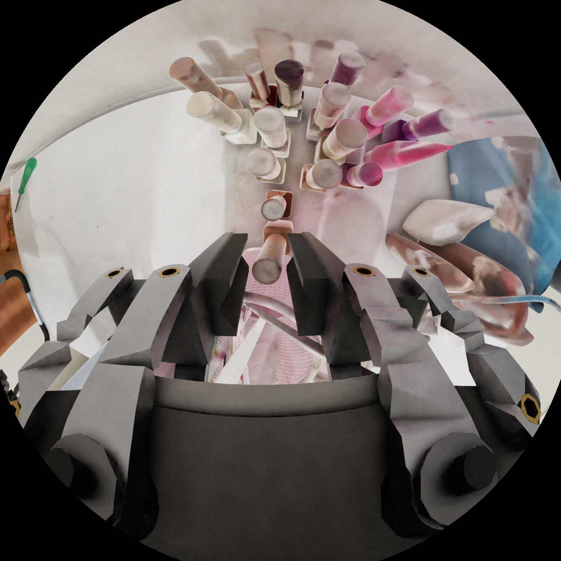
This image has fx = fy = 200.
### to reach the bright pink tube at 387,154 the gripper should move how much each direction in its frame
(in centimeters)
right 7.5 / up 6.1 / forward 1.8

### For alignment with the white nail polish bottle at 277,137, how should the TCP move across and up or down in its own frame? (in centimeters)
right 0.6 / up 6.3

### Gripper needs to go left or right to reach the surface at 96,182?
left

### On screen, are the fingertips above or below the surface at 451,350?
above

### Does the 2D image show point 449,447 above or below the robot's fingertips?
below

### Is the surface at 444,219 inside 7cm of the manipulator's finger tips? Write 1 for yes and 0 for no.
0

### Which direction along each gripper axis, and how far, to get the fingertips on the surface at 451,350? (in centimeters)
right 28.2 / down 16.9 / forward 4.0

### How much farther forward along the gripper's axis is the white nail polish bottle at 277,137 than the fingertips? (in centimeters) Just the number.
1.2

